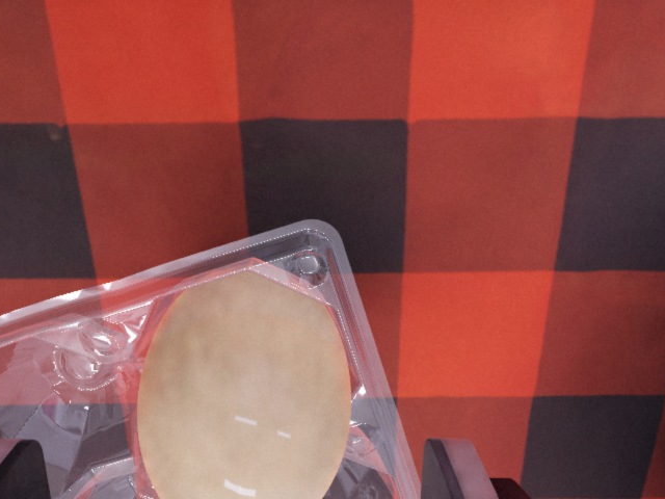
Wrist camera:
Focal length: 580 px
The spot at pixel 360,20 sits 129mm from the camera.
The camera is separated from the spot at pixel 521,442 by 179mm.
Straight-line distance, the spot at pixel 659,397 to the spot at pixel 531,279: 59mm.
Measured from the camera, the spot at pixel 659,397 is 175mm away.
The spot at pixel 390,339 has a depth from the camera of 162mm.
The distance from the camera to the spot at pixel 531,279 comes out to 157mm.
